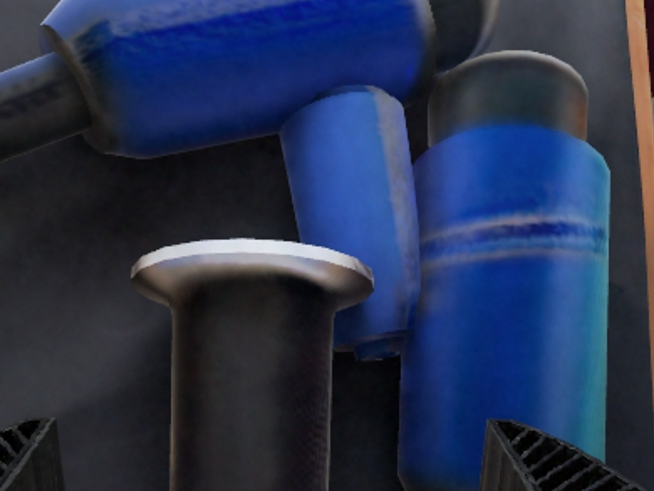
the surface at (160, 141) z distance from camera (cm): 26.0
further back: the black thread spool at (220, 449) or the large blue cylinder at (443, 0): large blue cylinder
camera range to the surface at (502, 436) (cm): 15.1
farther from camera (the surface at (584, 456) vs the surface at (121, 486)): surface at (121, 486)
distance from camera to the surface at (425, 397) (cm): 23.5
